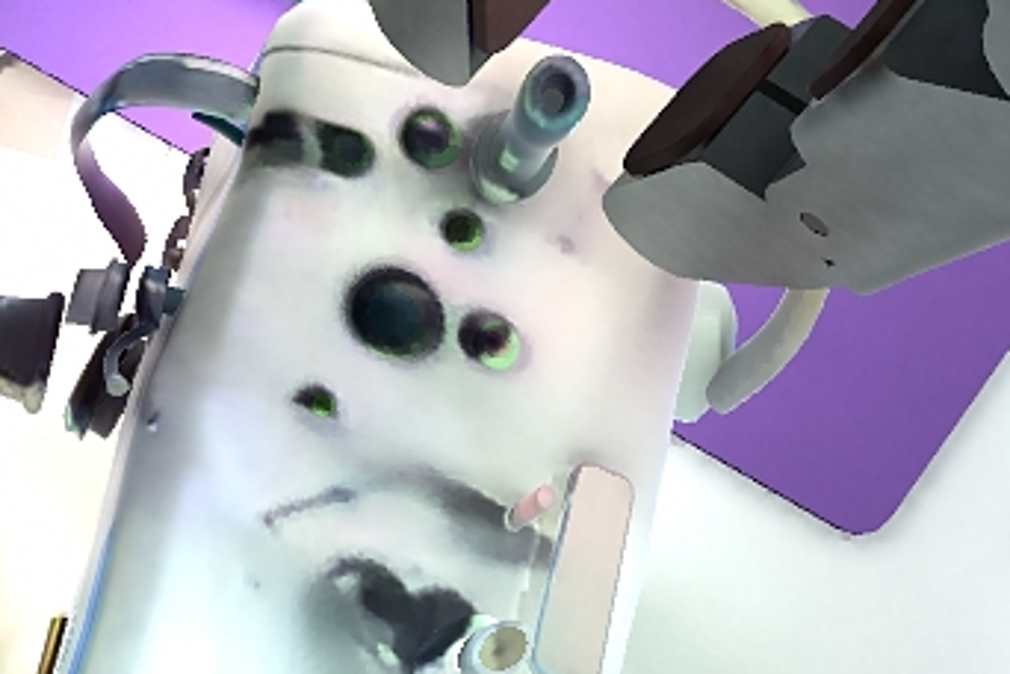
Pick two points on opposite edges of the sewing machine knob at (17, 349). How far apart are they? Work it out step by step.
Real size ≈ 2.2 cm
Edges: (8, 398), (28, 298)
Size in pixels = √((28 - 8)² + (398 - 298)²) = 102 px
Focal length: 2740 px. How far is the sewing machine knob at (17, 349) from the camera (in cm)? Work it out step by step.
Distance from the camera = focal length · real size / size in pixels = 2740 · 2.2 / 102 = 59.1 cm
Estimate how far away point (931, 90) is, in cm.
35.2
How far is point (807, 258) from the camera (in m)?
0.418
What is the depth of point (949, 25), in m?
0.358
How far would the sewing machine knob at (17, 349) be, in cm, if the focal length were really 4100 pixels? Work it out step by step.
Distance from the camera = focal length · real size / size in pixels = 4100 · 2.2 / 102 = 88.4 cm
